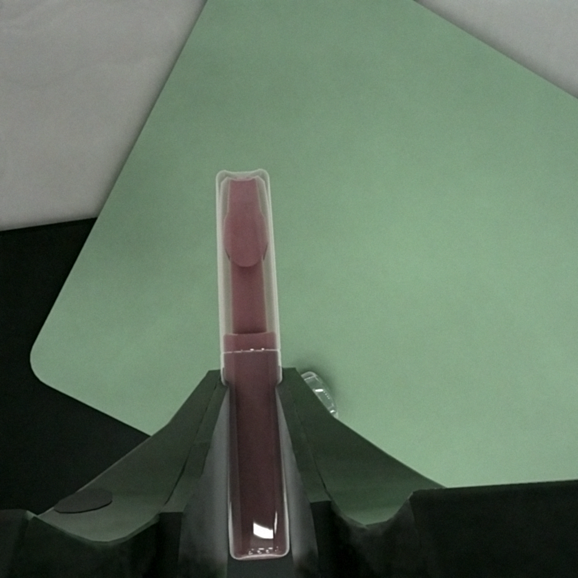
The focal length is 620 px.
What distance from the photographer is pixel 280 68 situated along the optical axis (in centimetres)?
25.8

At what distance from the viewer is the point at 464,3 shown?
0.265 m

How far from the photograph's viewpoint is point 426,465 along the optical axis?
0.284m

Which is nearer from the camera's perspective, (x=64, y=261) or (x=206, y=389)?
(x=206, y=389)

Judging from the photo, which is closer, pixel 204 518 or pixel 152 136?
pixel 204 518

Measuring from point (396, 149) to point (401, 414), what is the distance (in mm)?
118

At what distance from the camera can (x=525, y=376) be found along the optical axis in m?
0.281

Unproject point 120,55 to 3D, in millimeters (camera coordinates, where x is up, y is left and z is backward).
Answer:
(98, 71, -259)

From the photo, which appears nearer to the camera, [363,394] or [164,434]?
[164,434]

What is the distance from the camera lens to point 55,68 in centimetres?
25.8

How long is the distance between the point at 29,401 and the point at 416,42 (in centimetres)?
22.9

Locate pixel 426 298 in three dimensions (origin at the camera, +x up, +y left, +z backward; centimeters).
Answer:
(-0.4, -6.1, -27.4)

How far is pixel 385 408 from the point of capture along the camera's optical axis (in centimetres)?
28.0

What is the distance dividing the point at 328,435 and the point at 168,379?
0.607ft

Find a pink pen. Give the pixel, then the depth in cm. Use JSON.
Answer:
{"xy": [260, 422], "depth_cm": 12.7}

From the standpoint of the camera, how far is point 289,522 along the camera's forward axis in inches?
5.08

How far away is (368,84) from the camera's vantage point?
0.260 metres

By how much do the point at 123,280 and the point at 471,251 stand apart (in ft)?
0.500
